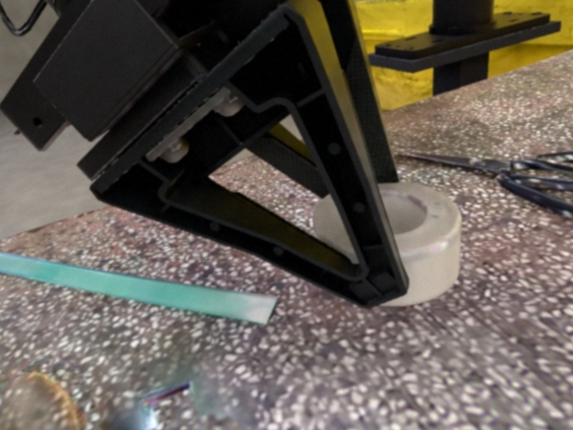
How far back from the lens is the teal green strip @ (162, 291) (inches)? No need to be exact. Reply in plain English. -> The depth is 9 in.
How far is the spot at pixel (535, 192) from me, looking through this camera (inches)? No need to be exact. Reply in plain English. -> Estimated at 10 in.
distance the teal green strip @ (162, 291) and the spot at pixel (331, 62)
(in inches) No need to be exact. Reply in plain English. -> The distance is about 6 in.
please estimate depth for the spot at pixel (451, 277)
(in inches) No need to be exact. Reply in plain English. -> That's 5 in.
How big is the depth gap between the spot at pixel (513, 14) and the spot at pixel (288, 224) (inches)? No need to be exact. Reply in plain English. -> Something like 18 in.
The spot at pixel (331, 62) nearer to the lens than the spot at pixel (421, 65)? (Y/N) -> Y
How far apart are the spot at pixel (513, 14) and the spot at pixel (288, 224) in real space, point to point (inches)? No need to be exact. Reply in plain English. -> approx 23 in
